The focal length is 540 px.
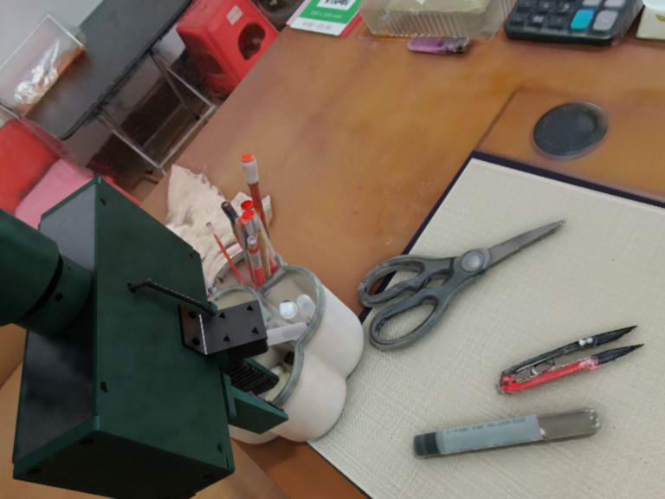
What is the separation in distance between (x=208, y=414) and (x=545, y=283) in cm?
28.5

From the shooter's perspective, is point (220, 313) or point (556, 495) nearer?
point (220, 313)

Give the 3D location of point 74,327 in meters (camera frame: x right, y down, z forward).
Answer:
(-0.112, 0.034, 0.235)

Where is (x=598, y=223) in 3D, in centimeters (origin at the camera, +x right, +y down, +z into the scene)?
(21.3, -2.0, 42.9)

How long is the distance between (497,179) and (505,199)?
0.081ft

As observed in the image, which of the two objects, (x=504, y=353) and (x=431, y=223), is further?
(x=431, y=223)

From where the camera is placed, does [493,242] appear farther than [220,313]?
Yes

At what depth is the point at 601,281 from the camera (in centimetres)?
40.6

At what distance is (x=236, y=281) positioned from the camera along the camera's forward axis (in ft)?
1.634

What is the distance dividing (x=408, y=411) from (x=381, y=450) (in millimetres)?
36

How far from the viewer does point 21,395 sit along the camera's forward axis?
0.229 metres

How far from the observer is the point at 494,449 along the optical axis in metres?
0.382

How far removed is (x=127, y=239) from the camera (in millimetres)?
286

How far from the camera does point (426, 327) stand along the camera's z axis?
443 mm

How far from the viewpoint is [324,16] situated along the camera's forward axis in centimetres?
76.7

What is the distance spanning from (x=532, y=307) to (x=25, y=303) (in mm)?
347

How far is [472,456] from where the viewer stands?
1.269ft

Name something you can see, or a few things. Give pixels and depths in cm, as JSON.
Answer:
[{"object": "red pen", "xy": [250, 178], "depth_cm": 39.5}, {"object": "dark grey scissors", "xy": [472, 265], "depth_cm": 44.9}, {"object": "grey marker", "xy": [487, 439], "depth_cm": 37.1}, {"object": "purple lighter", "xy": [441, 41], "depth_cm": 61.3}]
